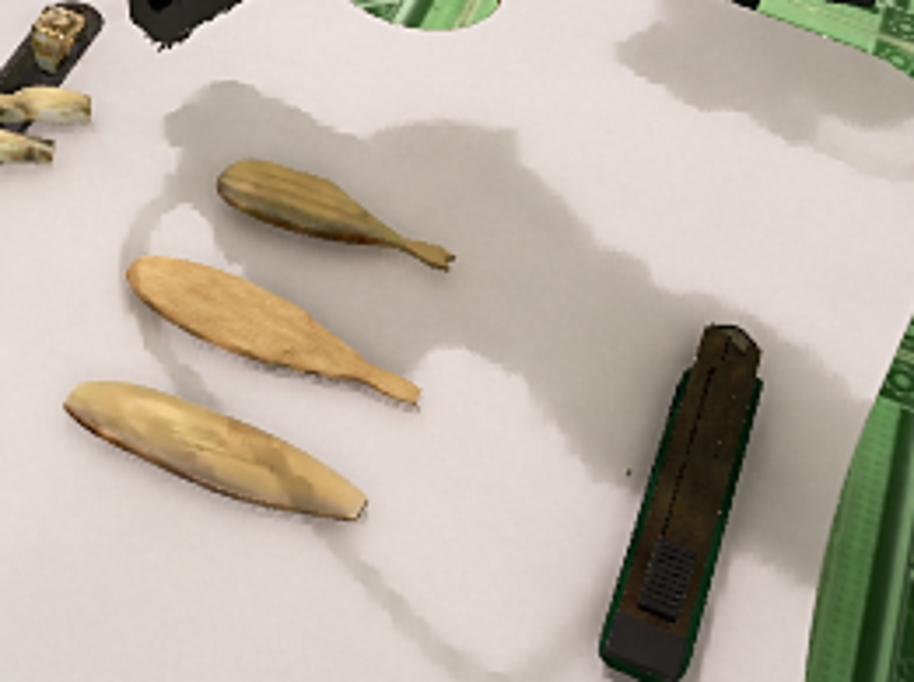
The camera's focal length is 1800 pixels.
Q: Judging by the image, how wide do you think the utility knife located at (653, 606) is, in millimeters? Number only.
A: 28
